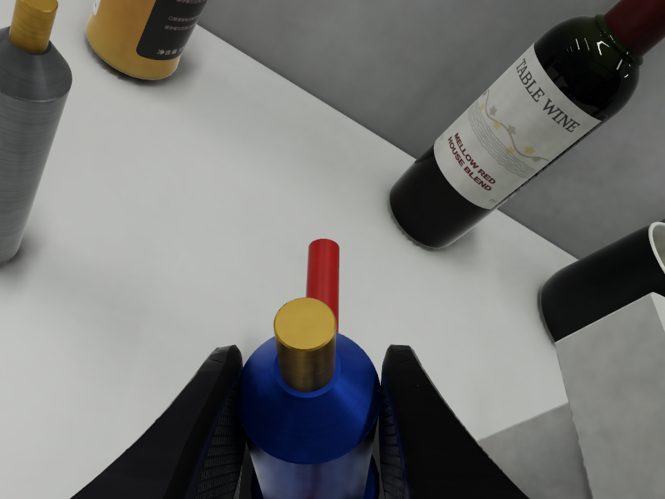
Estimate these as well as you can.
[request] Need depth of the grey cylinder near (3,92) from the camera.
[reply] Roughly 16.6 centimetres.
[request] depth from camera for the blue cylinder near (335,403)
[reply] Roughly 10.2 centimetres.
[request] Q: distance between the surface at (430,233) and the surface at (234,68)?
[reply] Roughly 17.5 centimetres.
[request] What's the depth of the dark wine bottle near (488,170) in this frame?
[reply] Roughly 34.8 centimetres.
[request] How far does the camera sit from the orange juice bottle near (142,12)?
[reply] Roughly 30.2 centimetres.
[request] Which of these is closer to the viewer: the surface at (298,388) or the surface at (234,68)?
[reply] The surface at (298,388).
